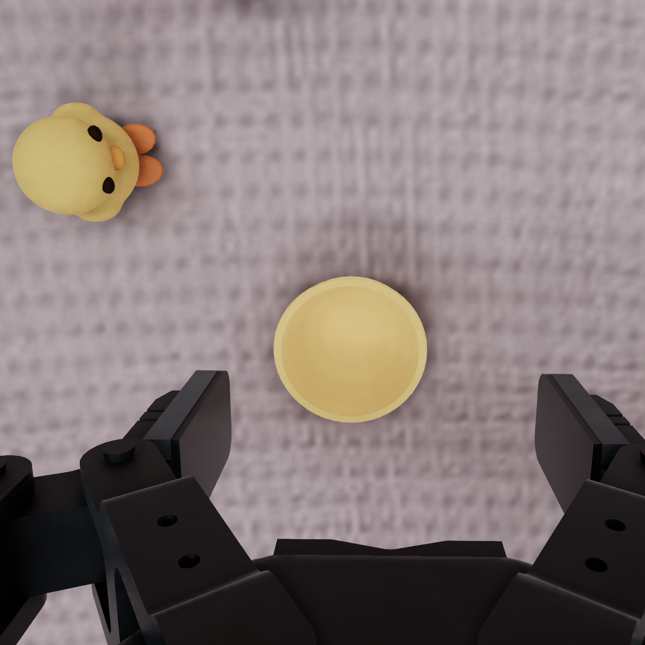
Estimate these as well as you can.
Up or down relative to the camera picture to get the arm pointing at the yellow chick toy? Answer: Up, toward the yellow chick toy.
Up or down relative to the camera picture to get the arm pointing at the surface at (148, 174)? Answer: Up, toward the surface at (148, 174).
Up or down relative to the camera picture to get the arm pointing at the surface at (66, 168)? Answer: Up, toward the surface at (66, 168).
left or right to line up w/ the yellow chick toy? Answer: Hmm, left.
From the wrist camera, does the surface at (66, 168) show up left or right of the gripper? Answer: The answer is left.
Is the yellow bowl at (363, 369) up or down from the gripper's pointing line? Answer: Go down.
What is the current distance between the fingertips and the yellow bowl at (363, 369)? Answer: Looks like 6.8 cm.
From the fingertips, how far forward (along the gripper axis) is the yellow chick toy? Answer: The yellow chick toy: 2.9 cm.
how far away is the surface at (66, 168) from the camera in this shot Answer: It's about 16.6 cm away.
